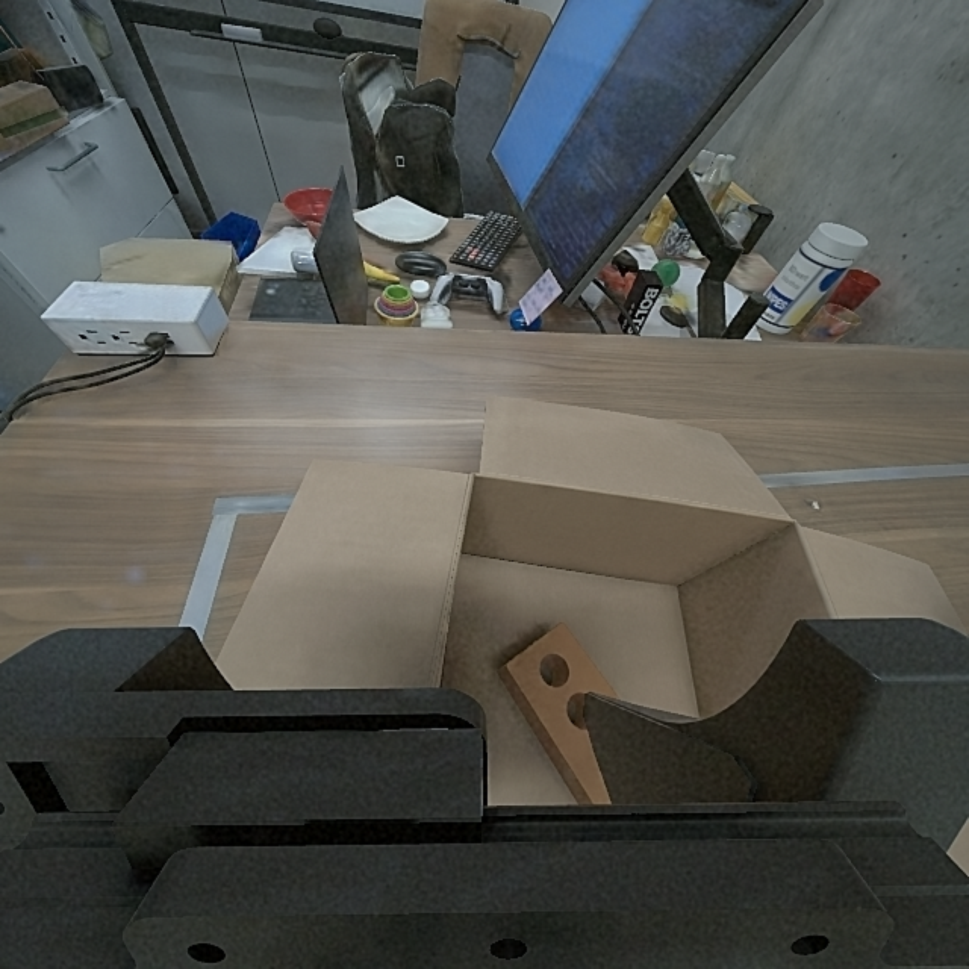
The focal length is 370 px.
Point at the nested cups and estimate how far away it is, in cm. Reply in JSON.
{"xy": [403, 314], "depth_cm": 71.6}
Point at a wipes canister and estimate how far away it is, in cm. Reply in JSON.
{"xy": [816, 259], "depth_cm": 80.6}
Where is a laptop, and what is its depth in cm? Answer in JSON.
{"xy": [333, 303], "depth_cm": 54.0}
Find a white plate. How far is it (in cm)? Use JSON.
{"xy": [391, 218], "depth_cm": 100.7}
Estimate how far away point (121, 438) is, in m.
0.362
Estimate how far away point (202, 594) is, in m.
0.295
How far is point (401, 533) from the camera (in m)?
0.202
